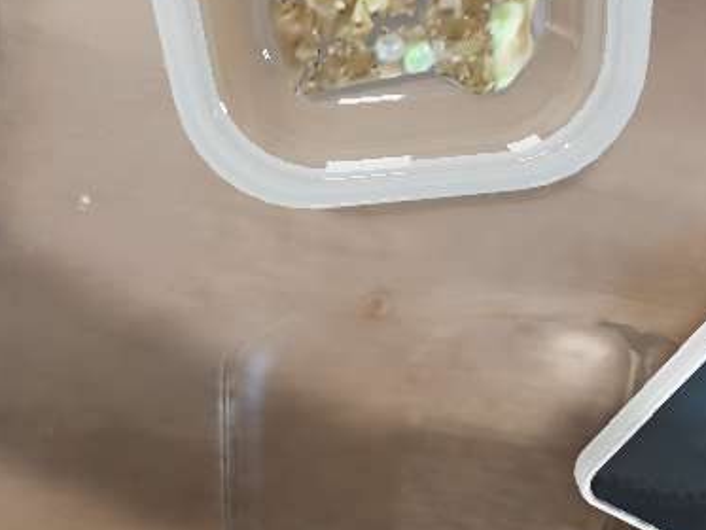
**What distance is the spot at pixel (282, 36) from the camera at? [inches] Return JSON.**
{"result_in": 8.0}

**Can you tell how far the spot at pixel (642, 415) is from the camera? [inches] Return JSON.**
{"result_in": 10.3}

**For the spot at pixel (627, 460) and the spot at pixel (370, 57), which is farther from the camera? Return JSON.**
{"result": "spot at pixel (627, 460)"}

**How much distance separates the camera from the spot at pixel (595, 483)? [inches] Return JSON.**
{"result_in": 10.9}

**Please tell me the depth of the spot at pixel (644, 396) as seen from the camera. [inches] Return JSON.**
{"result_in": 10.4}

